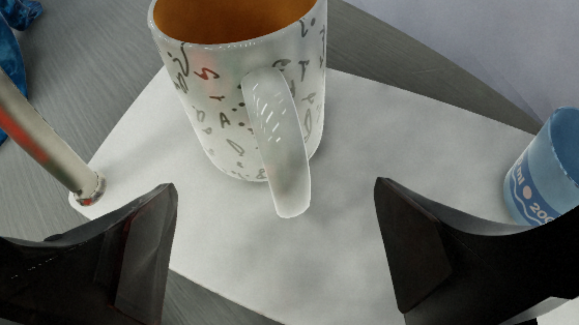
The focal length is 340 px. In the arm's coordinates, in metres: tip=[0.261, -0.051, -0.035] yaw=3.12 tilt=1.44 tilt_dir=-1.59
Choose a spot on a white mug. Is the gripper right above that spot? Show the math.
White mug: pixel (248, 36)
Spot straight below the gripper: (278, 204)
Gap right in the picture ≈ -0.018 m
Gap up in the picture ≈ 0.120 m
Picture right, in the arm's axes = (cos(yaw), sin(yaw)) = (cos(3.12), sin(3.12)) = (-1.000, 0.022)
Picture up, in the arm's axes = (-sin(yaw), cos(yaw)) = (-0.022, -1.000)
Move = gap right × picture right + gap up × picture up = -0.018 × (-1.000, 0.022) + 0.120 × (-0.022, -1.000) = (0.015, -0.120) m
Goal = tip + move = (0.261, -0.051) + (0.015, -0.120) = (0.276, -0.171) m
Distance to move = √(0.015² + (-0.120)²) = 0.121 m
Lined up (within 0.02 m)? 0.121 ≥ 0.02, so no
